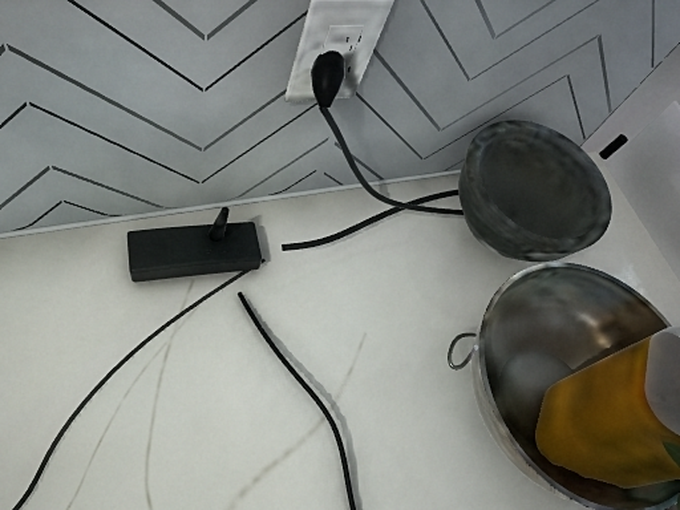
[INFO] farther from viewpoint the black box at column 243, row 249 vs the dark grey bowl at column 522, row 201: The dark grey bowl
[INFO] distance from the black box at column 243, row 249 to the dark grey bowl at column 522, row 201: 39 cm
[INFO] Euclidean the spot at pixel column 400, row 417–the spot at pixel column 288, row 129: 35 cm
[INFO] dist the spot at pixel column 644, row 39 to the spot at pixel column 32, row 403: 81 cm
